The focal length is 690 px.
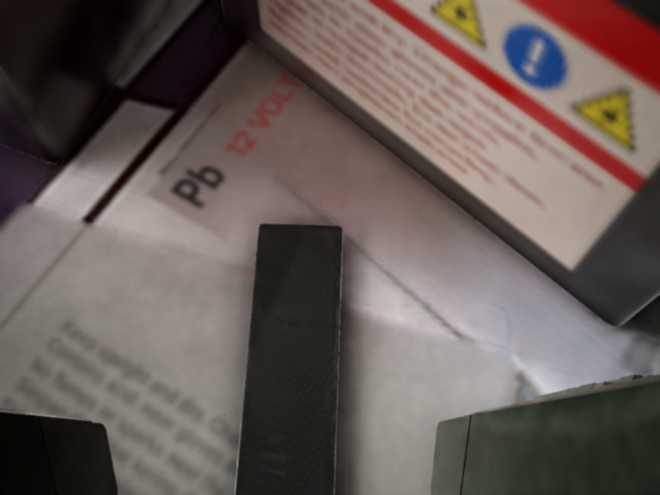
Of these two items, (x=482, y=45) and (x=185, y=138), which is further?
(x=185, y=138)

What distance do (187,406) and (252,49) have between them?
0.082 m

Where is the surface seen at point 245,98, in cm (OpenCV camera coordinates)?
(-1.9, -3.3, 15.4)

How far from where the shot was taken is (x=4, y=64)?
4.74 inches

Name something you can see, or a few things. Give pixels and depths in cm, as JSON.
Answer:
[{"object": "dark grey strip", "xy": [294, 279], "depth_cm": 13.0}]

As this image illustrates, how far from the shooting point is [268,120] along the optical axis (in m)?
0.152

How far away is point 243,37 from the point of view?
161 millimetres

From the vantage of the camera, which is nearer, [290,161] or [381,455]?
[381,455]

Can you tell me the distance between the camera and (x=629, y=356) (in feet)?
0.424

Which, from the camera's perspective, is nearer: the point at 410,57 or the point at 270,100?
the point at 410,57

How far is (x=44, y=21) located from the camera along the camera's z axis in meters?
0.126

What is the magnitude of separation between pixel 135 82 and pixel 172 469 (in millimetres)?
85

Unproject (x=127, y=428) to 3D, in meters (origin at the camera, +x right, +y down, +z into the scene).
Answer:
(-0.036, 0.032, 0.124)

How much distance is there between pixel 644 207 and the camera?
0.336 ft

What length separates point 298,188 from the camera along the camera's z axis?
145 mm

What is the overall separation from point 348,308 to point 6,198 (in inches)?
2.95

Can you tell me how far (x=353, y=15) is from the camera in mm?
123
